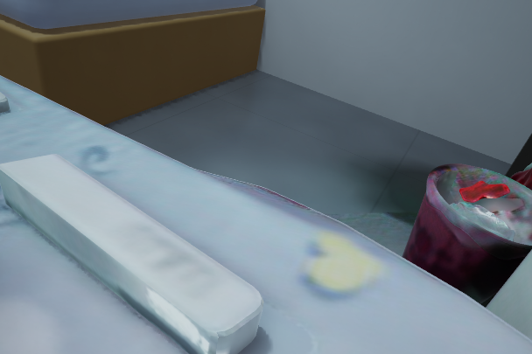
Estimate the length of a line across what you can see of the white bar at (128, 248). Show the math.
Real span ≈ 3.7 cm
Endpoints: (101, 281), (153, 218)
Span in the image = √((153 − 101)² + (281 − 218)²) = 82 px
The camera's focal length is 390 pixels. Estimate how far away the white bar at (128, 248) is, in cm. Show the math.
Depth = focal length × real span / span in the image = 390 × 3.7 / 82 = 17.6 cm
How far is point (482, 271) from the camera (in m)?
0.789
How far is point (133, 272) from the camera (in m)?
0.163
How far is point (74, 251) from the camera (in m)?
0.186
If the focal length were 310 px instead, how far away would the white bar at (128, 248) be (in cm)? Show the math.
Depth = focal length × real span / span in the image = 310 × 3.7 / 82 = 14.0 cm
